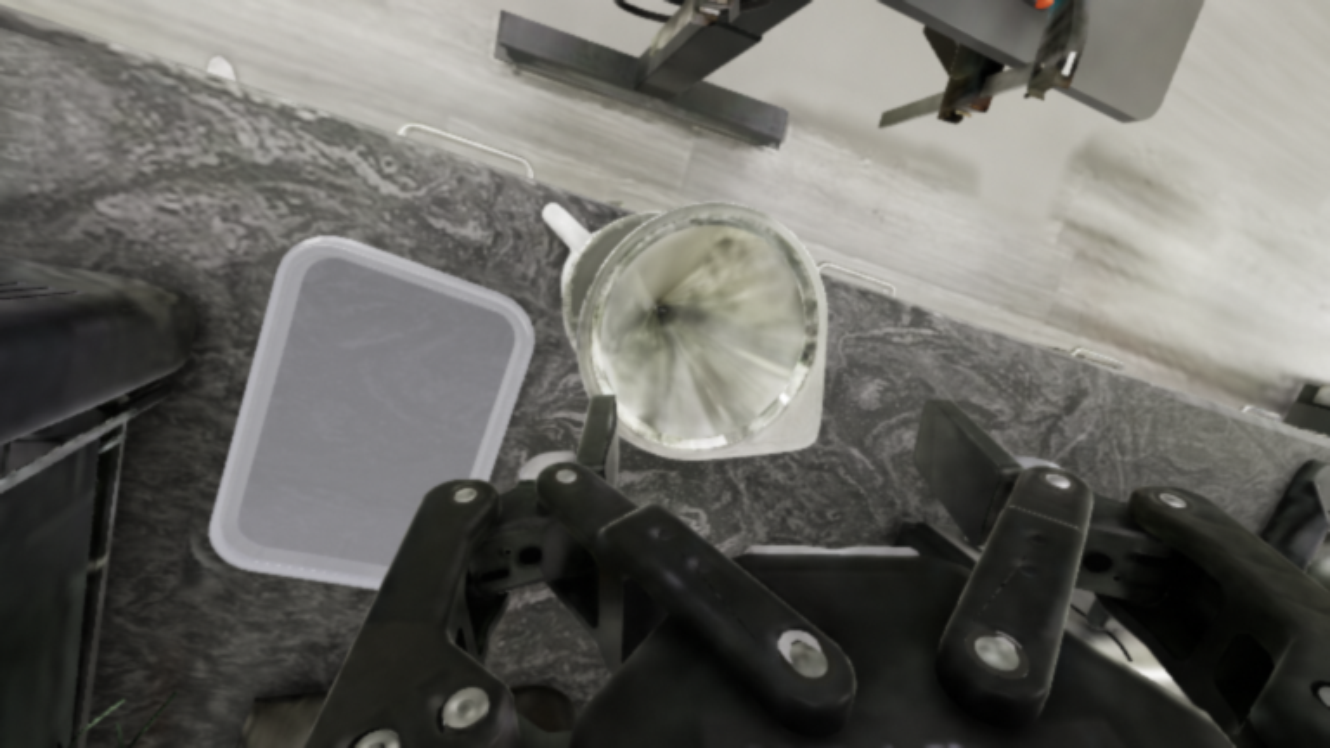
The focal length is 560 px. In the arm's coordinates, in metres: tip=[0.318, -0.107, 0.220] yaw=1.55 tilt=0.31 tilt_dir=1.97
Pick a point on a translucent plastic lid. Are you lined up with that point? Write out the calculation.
Translucent plastic lid: at (387, 419)
Where the gripper would land: (647, 321)
Error right in the image ≈ -0.150 m
Error up in the image ≈ -0.080 m
Image right, in the arm's axes = (cos(yaw), sin(yaw)) = (cos(1.55), sin(1.55)) = (0.021, 1.000)
Image up, in the arm's axes = (-sin(yaw), cos(yaw)) = (-1.000, 0.021)
Move = error right · image right + error up · image up = -0.150 · (0.021, 1.000) + (-0.080) · (-1.000, 0.021) = (0.077, -0.152) m
New position = tip + move = (0.318, -0.107) + (0.077, -0.152) = (0.395, -0.259) m
Distance to move = √(0.077² + (-0.152)²) = 0.170 m
Lined up (within 0.02 m)? 0.170 ≥ 0.02, so no
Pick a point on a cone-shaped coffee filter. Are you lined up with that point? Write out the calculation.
Cone-shaped coffee filter: at (693, 329)
Where the gripper would land: (647, 321)
Error right in the image ≈ 0.023 m
Error up in the image ≈ -0.004 m
Image right, in the arm's axes = (cos(yaw), sin(yaw)) = (cos(1.55), sin(1.55)) = (0.021, 1.000)
Image up, in the arm's axes = (-sin(yaw), cos(yaw)) = (-1.000, 0.021)
Move = error right · image right + error up · image up = 0.023 · (0.021, 1.000) + (-0.004) · (-1.000, 0.021) = (0.004, 0.023) m
New position = tip + move = (0.318, -0.107) + (0.004, 0.023) = (0.322, -0.084) m
Distance to move = √(0.004² + 0.023²) = 0.023 m
Lined up (within 0.02 m)? 0.023 ≥ 0.02, so no
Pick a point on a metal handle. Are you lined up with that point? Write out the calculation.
Metal handle: at (522, 160)
Where the gripper would land: (647, 321)
Error right in the image ≈ -0.048 m
Error up in the image ≈ 0.094 m
Image right, in the arm's axes = (cos(yaw), sin(yaw)) = (cos(1.55), sin(1.55)) = (0.021, 1.000)
Image up, in the arm's axes = (-sin(yaw), cos(yaw)) = (-1.000, 0.021)
Move = error right · image right + error up · image up = -0.048 · (0.021, 1.000) + 0.094 · (-1.000, 0.021) = (-0.095, -0.046) m
New position = tip + move = (0.318, -0.107) + (-0.095, -0.046) = (0.223, -0.153) m
Distance to move = √((-0.095)² + (-0.046)²) = 0.106 m
Lined up (within 0.02 m)? 0.106 ≥ 0.02, so no
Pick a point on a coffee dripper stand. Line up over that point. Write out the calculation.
Coffee dripper stand: at (586, 257)
Where the gripper would land: (647, 321)
Error right in the image ≈ -0.030 m
Error up in the image ≈ 0.032 m
Image right, in the arm's axes = (cos(yaw), sin(yaw)) = (cos(1.55), sin(1.55)) = (0.021, 1.000)
Image up, in the arm's axes = (-sin(yaw), cos(yaw)) = (-1.000, 0.021)
Move = error right · image right + error up · image up = -0.030 · (0.021, 1.000) + 0.032 · (-1.000, 0.021) = (-0.033, -0.029) m
New position = tip + move = (0.318, -0.107) + (-0.033, -0.029) = (0.285, -0.136) m
Distance to move = √((-0.033)² + (-0.029)²) = 0.044 m
Lined up before the move (within 0.02 m)? 0.044 ≥ 0.02, so no
